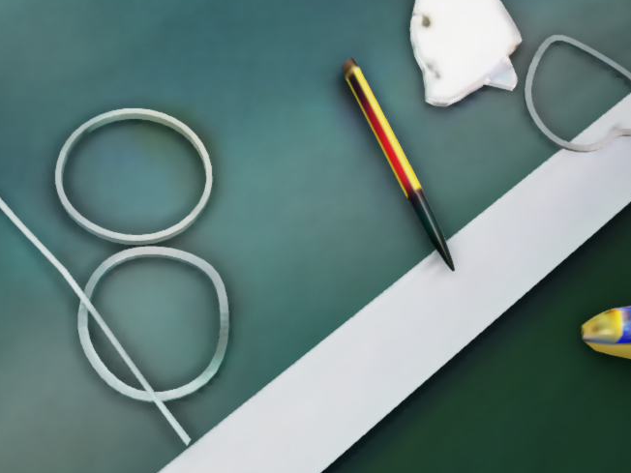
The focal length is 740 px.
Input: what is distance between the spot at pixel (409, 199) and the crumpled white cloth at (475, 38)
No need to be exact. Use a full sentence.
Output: The actual distance between the spot at pixel (409, 199) and the crumpled white cloth at (475, 38) is close to 12 centimeters.
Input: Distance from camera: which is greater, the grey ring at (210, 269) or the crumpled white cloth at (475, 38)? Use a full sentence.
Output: Of the grey ring at (210, 269) and the crumpled white cloth at (475, 38), the more distant from the viewpoint is the crumpled white cloth.
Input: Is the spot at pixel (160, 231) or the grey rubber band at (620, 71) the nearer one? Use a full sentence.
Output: Comparing how far the spot at pixel (160, 231) and the grey rubber band at (620, 71) are from the camera, the nearer is the spot at pixel (160, 231).
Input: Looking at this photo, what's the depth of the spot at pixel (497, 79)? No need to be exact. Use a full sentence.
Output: By my estimate, the spot at pixel (497, 79) is 46 centimeters from the camera.
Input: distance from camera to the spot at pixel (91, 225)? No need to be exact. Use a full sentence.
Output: From the viewpoint of this photo, the spot at pixel (91, 225) is 38 centimeters away.
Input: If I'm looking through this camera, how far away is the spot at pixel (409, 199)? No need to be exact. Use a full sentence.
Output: The picture puts the spot at pixel (409, 199) at a depth of 42 centimeters.
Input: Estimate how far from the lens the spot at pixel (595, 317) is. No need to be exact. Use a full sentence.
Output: Looking through the camera, the spot at pixel (595, 317) is about 42 centimeters away.
